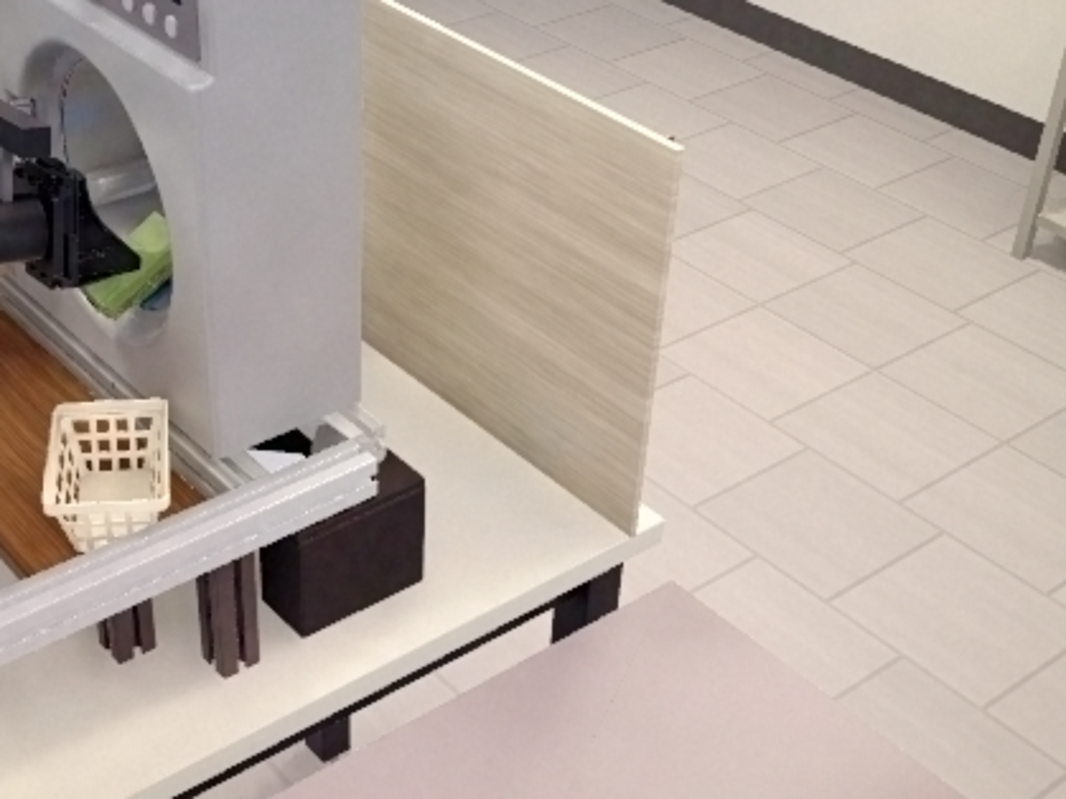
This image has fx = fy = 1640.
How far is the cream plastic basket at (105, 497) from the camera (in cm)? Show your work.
Actual size ≈ 10.2 cm
Edges: (43, 475), (167, 475)
Size in pixels = 167 − 43 = 124 px
Distance = focal length × actual size / size in pixels = 1640 × 10.2 / 124 = 134.9 cm
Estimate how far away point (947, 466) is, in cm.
296.6
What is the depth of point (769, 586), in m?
2.688
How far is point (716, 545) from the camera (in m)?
2.770
